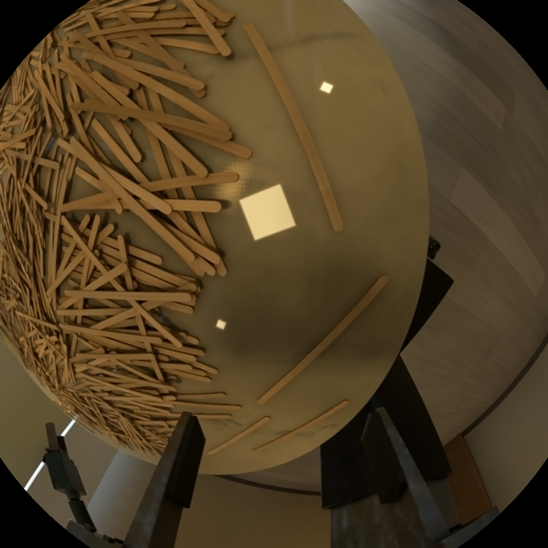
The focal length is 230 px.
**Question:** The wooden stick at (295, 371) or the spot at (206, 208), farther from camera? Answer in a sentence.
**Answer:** Looking at the wooden stick at (295, 371) and the spot at (206, 208), the one further back is the wooden stick at (295, 371).

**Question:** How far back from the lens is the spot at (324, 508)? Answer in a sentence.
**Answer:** Along the camera's viewing axis, the spot at (324, 508) is 180 mm out.

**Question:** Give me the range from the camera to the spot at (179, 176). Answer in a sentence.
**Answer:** The spot at (179, 176) sits 109 mm from the camera.

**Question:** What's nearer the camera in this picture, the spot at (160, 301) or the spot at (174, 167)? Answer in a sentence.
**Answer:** Out of the spot at (160, 301) and the spot at (174, 167), closest to the camera is the spot at (174, 167).

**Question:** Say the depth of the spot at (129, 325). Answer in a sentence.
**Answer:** The distance between the lens and the spot at (129, 325) is 147 mm.

